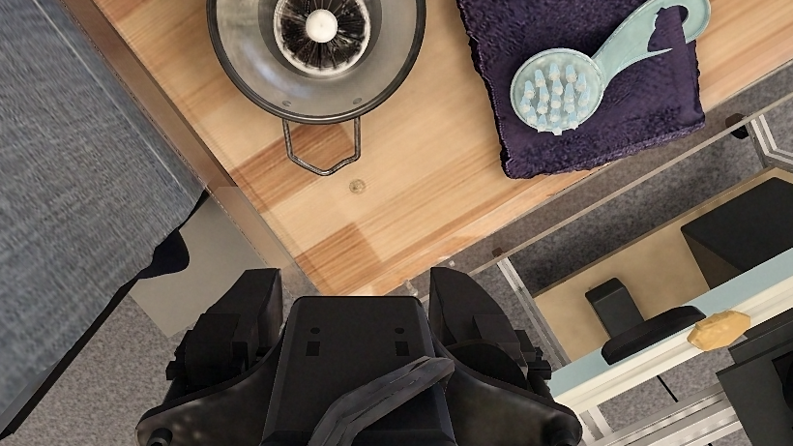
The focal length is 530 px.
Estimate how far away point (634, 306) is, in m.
0.857
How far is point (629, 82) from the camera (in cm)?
26.4
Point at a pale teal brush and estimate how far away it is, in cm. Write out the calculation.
Location: (556, 85)
Opposite edges: (515, 111), (710, 14)
Span in the image = √((710 − 515)² + (111 − 14)²) = 218 px
Physical span ≈ 10.2 cm
Distance = focal length × physical span / span in the image = 530 × 10.2 / 218 = 24.8 cm
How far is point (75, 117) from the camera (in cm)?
23.2
